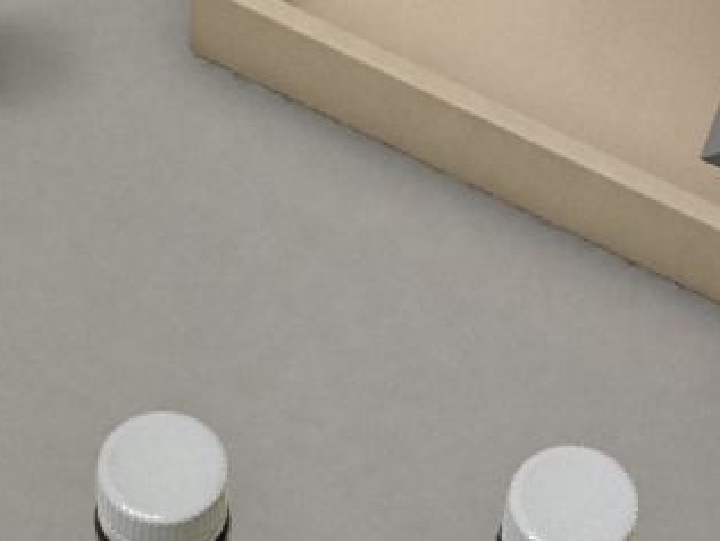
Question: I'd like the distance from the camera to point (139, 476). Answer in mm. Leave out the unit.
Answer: 549

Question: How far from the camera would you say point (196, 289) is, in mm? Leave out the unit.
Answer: 666

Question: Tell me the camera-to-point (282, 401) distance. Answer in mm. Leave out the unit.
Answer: 651

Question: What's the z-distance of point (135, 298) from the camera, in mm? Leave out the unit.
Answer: 663

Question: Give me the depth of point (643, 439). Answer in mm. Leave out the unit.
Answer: 651

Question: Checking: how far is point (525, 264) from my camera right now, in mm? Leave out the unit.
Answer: 674

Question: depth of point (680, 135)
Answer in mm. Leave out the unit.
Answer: 691

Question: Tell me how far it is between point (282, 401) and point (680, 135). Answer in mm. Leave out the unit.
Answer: 109

